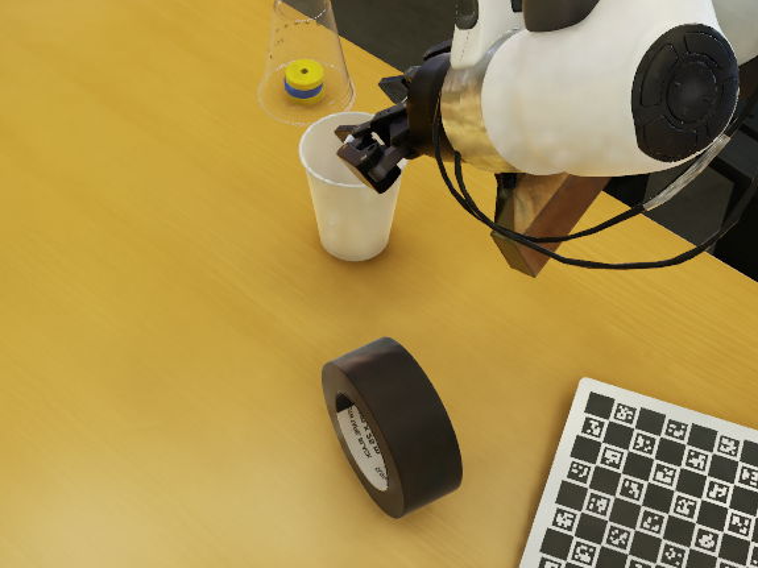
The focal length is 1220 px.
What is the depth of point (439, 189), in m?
1.116
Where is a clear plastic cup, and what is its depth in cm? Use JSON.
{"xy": [299, 38], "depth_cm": 110.2}
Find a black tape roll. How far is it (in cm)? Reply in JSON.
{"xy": [410, 418], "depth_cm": 82.0}
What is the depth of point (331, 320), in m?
1.012
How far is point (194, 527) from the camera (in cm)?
88.5
